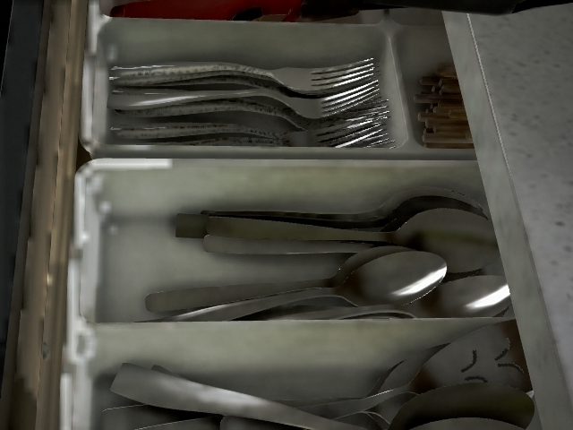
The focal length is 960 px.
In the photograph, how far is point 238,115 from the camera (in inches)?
27.90

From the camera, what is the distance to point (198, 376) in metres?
0.579

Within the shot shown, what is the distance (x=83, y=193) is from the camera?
594 mm

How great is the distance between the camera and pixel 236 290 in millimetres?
608

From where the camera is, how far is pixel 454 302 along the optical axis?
609 mm

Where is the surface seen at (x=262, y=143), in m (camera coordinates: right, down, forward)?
(-0.017, -0.050, 0.676)

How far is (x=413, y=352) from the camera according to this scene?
1.913 ft

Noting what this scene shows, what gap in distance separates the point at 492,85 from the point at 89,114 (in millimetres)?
265

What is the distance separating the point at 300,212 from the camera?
0.641 m

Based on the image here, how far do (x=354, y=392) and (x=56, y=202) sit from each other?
8.33 inches

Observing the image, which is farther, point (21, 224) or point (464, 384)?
point (464, 384)

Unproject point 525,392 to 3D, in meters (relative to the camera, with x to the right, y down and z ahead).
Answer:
(0.132, 0.098, 0.528)

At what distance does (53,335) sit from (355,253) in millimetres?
213

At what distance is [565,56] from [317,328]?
0.210m

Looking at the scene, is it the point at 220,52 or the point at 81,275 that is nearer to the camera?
the point at 81,275

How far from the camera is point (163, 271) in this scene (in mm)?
623

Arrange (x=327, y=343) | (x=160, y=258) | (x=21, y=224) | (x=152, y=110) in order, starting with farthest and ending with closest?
1. (x=152, y=110)
2. (x=160, y=258)
3. (x=327, y=343)
4. (x=21, y=224)
